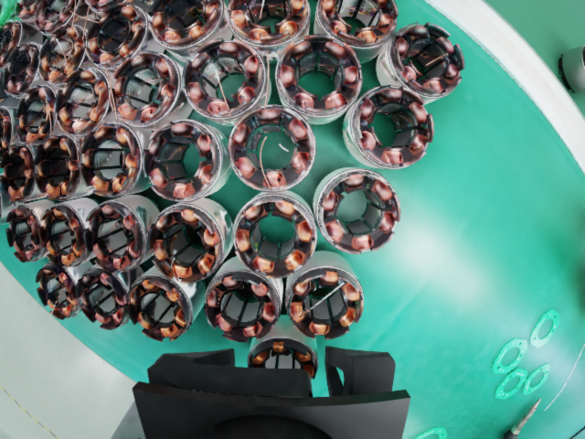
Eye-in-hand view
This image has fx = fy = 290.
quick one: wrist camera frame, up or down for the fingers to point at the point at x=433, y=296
Up

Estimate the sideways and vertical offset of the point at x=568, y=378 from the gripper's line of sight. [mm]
Right 370 millimetres / down 113 millimetres

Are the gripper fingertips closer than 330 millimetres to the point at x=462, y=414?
Yes

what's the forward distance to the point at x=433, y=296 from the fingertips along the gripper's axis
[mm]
About 6 millimetres

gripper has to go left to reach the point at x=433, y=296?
No

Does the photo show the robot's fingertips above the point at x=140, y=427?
Yes

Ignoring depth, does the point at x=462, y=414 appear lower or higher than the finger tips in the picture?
Lower

